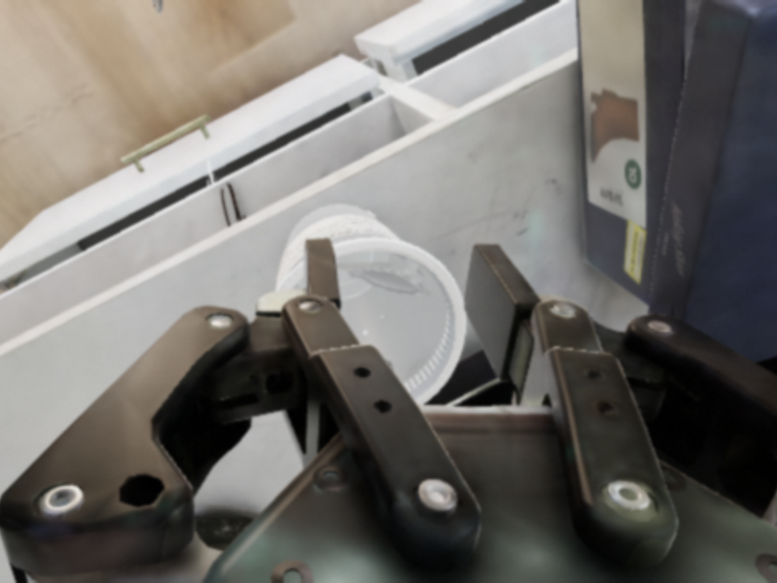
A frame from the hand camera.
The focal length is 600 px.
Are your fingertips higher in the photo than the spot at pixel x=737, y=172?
No.
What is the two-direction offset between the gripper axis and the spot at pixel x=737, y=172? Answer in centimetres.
Move 18.8cm right and 1.4cm down.
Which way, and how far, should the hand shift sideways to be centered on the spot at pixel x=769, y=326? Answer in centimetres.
Should be 27.7cm right.
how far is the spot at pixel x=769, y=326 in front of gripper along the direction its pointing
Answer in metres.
Close to 0.166m.
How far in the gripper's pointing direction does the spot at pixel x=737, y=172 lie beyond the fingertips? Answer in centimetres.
Approximately 12.4cm.
